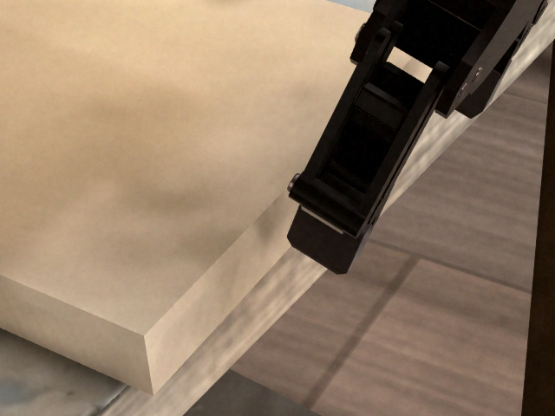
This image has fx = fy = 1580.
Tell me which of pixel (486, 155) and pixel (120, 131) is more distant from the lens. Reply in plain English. I'd go with pixel (486, 155).
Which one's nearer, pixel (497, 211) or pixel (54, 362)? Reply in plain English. Pixel (54, 362) is the nearer one.
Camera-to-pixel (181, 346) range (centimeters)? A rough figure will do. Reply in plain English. 38 cm or so.
